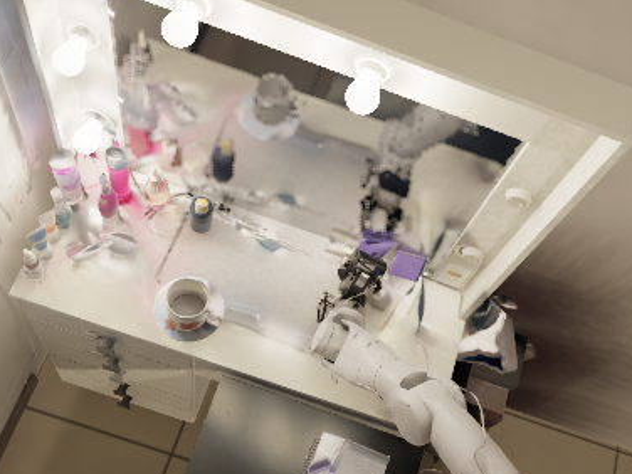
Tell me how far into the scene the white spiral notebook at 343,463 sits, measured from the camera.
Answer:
roughly 1.80 m
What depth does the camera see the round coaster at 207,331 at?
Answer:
roughly 1.87 m
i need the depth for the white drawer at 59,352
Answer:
roughly 2.21 m
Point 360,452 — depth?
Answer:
roughly 1.81 m
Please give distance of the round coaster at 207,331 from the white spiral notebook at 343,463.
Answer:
roughly 0.41 m
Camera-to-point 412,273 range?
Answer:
roughly 1.96 m
